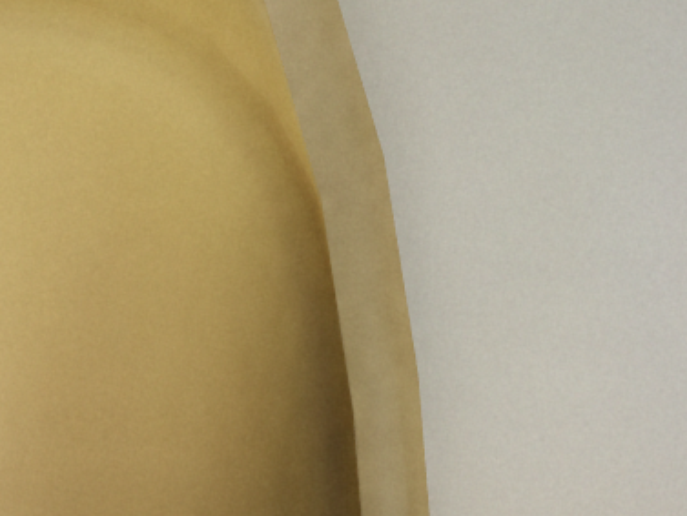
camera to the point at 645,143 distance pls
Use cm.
10.6 centimetres from the camera.
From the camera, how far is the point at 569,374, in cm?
It's about 10.8 centimetres away.
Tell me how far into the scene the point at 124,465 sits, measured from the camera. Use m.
I'd say 0.105 metres.
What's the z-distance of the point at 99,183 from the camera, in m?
About 0.106 metres from the camera.
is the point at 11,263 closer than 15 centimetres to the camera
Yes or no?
yes
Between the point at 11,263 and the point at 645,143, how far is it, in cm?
I get 4.8 centimetres.
